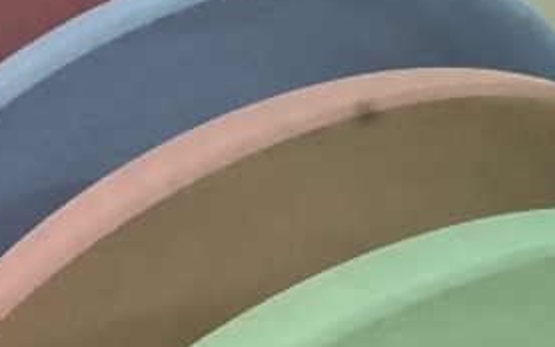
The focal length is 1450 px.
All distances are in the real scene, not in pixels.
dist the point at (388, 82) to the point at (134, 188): 4.4 cm.
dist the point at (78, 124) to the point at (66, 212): 5.7 cm.
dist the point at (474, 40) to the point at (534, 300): 7.1 cm.
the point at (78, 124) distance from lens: 27.4 cm.
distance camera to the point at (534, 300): 25.1 cm.
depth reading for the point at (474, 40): 30.2 cm.
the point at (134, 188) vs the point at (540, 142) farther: The point at (540, 142).
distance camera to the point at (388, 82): 22.7 cm.
